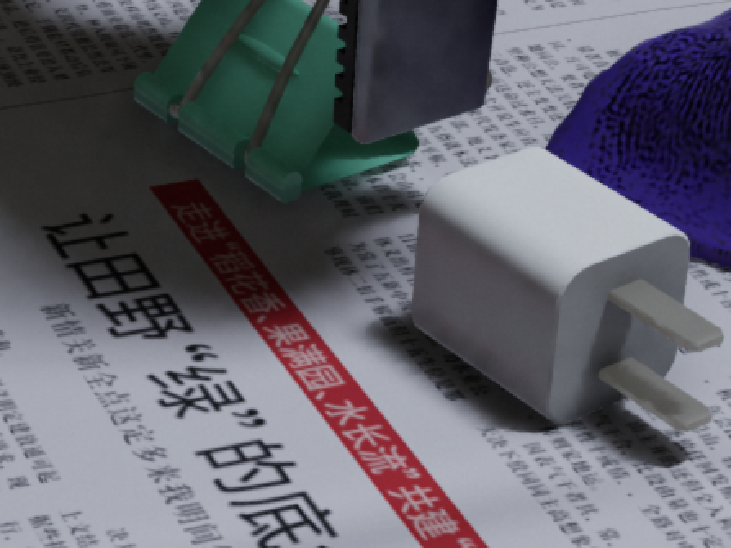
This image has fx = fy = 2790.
Any idea how far the green binder clip at (285, 128) is from the white charger plug at (514, 249)? Use millimetres. Tell me briefly.
Approximately 71 millimeters.
The white charger plug at (514, 249): more than 190 millimeters from the lens or not? (yes/no)
yes
Tell me the distance from the viewpoint to the green binder clip at (285, 128). Use millimetres. Tell me briefly.
Approximately 438 millimeters.
What distance separates the spot at pixel (715, 166) from the spot at pixel (565, 393)? Use millimetres. Tell me briefly.
Just about 69 millimeters.
What's the distance from my viewpoint to the spot at pixel (702, 26)? Use millimetres. Answer in a sentence.
Its depth is about 453 millimeters.
The spot at pixel (354, 85): less than 550 millimeters from camera? (yes/no)
yes
